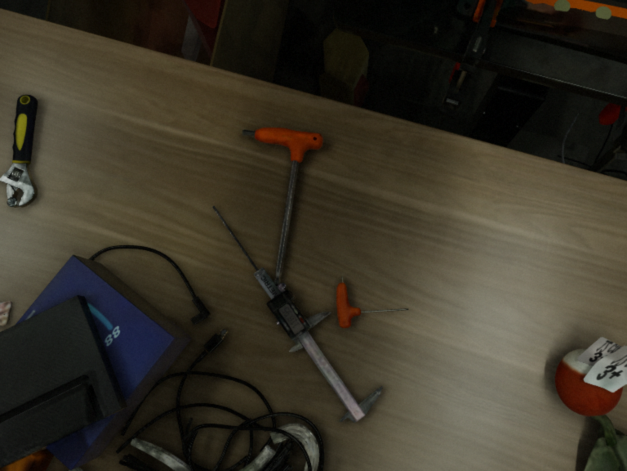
1. What's the distance to the blue purple box at (124,320) from the camera position?
[a] 1349mm
[b] 687mm
b
2. What's the distance to the point at (510,395) from the camera position?
[a] 725mm
[b] 1086mm
[c] 484mm
[d] 323mm
a
3. What's the distance to the black cable at (197,318) from the camera position?
[a] 757mm
[b] 1279mm
a
4. What's the distance to the silver caliper at (356,412) from the camera position?
[a] 2173mm
[b] 3763mm
[c] 724mm
[d] 1254mm
c
5. What's the distance to the point at (551,262) from the camera position?
[a] 1395mm
[b] 2579mm
[c] 4769mm
[d] 754mm
d
6. What's the distance to the point at (385,318) from the camera position?
[a] 2944mm
[b] 5824mm
[c] 1488mm
[d] 752mm
d
7. Let me know the depth of the point at (424,409).
[a] 380mm
[b] 728mm
b
8. Could you work out the distance between the black cable at (197,318) and the blue purple box at (124,320)?
[a] 103mm
[b] 191mm
a
